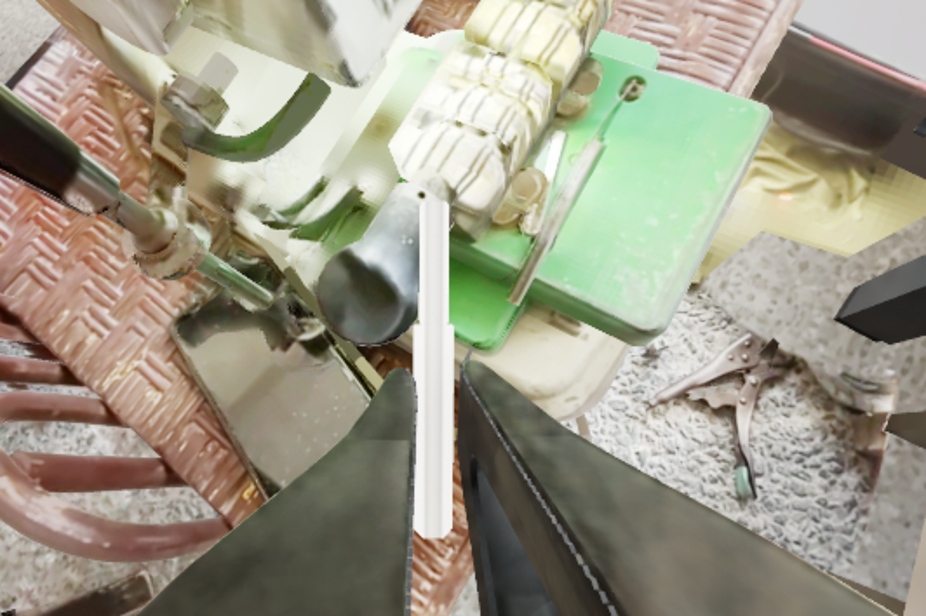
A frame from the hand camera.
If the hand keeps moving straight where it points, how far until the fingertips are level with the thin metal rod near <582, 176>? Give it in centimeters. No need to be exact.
12 centimeters.
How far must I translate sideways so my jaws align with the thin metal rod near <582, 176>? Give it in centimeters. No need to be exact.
Right 7 centimeters.
